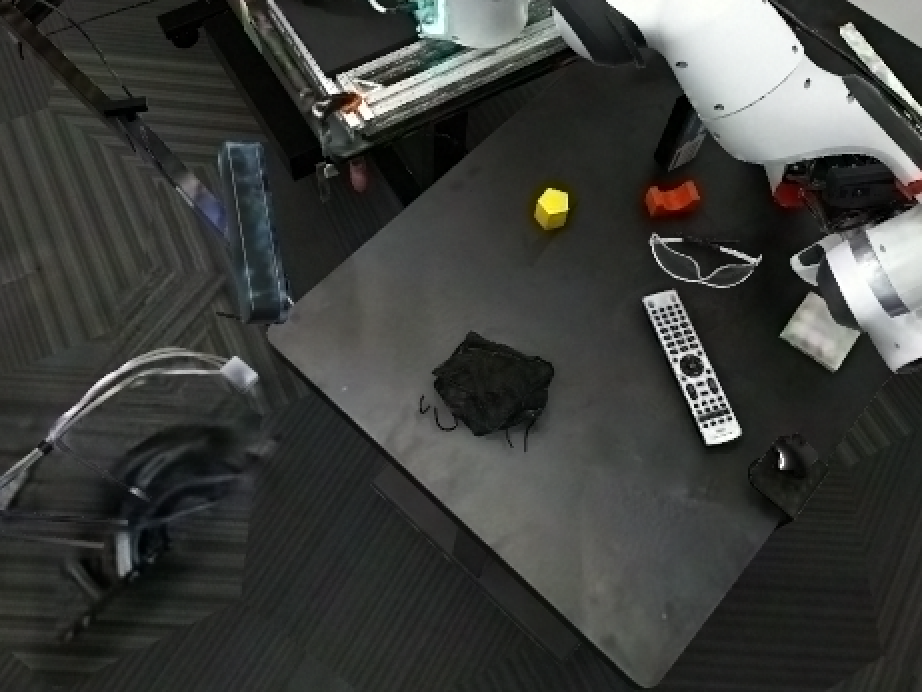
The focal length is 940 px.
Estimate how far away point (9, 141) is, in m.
2.27
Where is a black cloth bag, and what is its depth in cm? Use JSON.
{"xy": [499, 379], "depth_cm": 109.5}
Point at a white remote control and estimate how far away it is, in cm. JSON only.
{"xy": [683, 367], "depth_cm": 112.9}
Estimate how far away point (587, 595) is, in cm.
102.1
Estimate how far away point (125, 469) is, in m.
1.91
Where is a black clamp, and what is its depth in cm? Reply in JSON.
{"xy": [795, 463], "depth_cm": 100.8}
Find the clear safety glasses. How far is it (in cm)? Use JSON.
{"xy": [727, 273], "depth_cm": 118.0}
